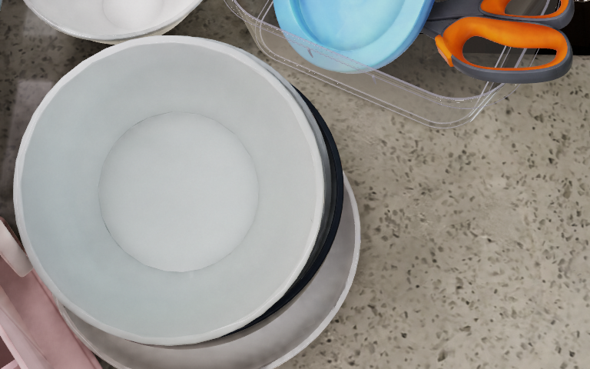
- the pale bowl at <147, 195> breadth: 15.1 centimetres
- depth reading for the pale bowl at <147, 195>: 56.0 centimetres
